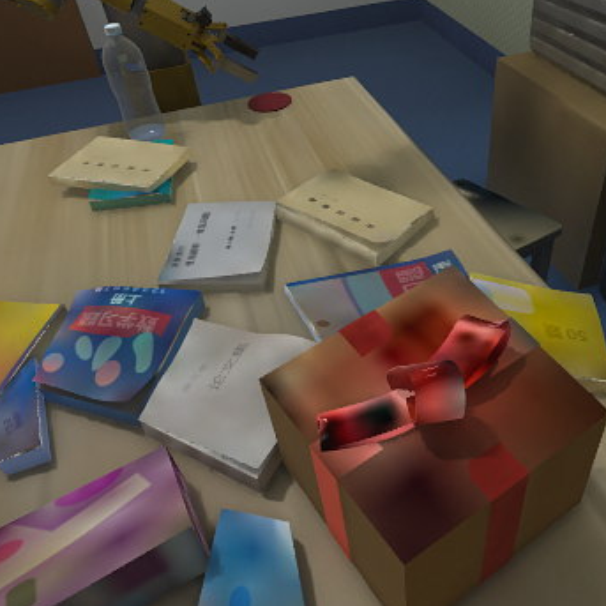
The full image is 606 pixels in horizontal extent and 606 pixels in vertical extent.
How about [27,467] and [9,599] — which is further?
[27,467]

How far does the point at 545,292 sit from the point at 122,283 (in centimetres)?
54.3

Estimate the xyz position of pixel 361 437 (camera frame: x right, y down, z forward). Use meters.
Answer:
(0.042, 0.095, 0.413)

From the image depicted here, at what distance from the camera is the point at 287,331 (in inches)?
27.20

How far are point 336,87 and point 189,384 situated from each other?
2.722 ft

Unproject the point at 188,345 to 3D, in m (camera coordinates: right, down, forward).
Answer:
(-0.125, 0.046, 0.656)

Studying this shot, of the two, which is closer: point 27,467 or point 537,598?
point 537,598

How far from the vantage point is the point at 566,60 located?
5.175ft

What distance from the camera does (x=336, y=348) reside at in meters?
0.485

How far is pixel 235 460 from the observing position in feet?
1.776

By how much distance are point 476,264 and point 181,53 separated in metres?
0.963

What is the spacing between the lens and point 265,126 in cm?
110.6

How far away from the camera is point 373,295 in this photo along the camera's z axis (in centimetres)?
68.2

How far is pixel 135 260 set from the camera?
32.92 inches

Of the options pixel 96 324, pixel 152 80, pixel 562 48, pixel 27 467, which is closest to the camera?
pixel 27 467

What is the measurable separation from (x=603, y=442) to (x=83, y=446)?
19.99 inches

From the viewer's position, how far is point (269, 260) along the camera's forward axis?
796 mm
